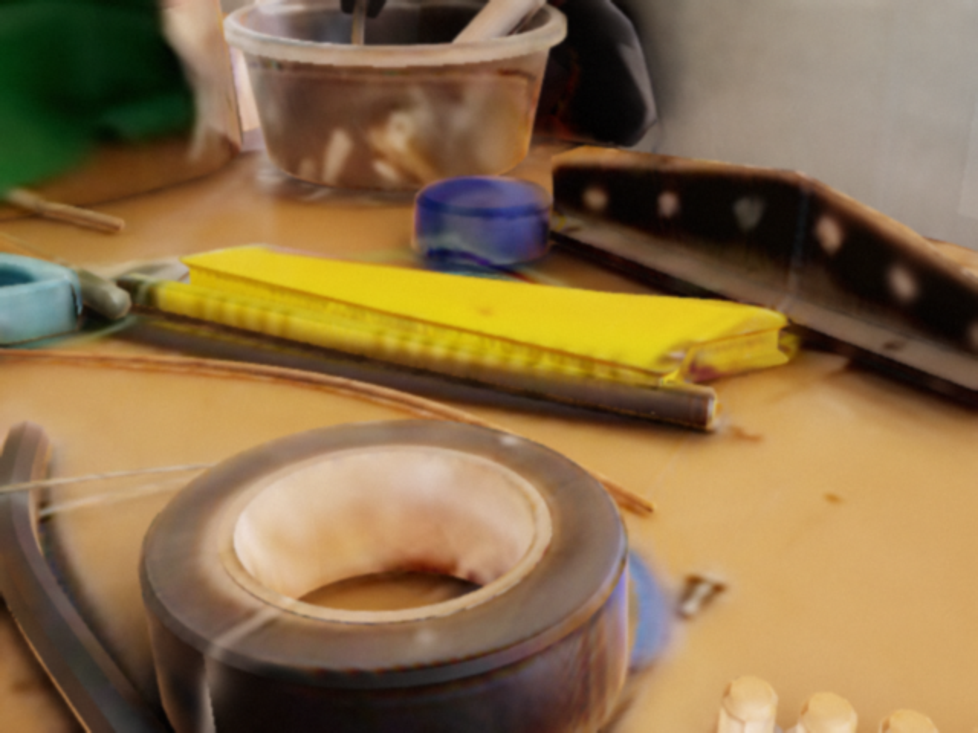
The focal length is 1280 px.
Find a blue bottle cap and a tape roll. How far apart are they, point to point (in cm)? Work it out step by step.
Blue bottle cap: at (472, 223), depth ~ 31.0 cm
Tape roll: at (266, 532), depth ~ 17.9 cm
Difference in the image plane ~ 6.4 cm
Depth difference = 31.0 - 17.9 = 13.1 cm
Straight-line distance = sqrt(difference in the image plane**2 + depth difference**2) = sqrt(6.4**2 + 13.1**2) = 14.6 cm
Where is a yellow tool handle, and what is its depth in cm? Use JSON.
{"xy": [347, 297], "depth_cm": 26.8}
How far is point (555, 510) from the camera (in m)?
0.172
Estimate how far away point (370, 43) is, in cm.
42.9
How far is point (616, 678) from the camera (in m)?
0.164
